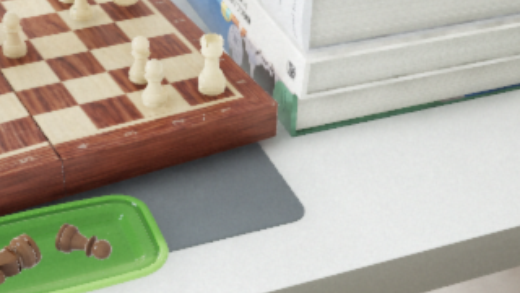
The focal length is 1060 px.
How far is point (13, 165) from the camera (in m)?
0.597
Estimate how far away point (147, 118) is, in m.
0.643
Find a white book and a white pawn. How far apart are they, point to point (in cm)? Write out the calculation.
White book: at (397, 56), depth ~ 67.2 cm
White pawn: at (155, 67), depth ~ 63.9 cm
Offset in the image plane ~ 14.9 cm
Depth offset = 67.2 - 63.9 = 3.3 cm
Distance = sqrt(offset in the image plane**2 + depth offset**2) = sqrt(14.9**2 + 3.3**2) = 15.3 cm
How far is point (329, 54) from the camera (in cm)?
64.9
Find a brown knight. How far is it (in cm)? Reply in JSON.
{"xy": [0, 267], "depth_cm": 54.6}
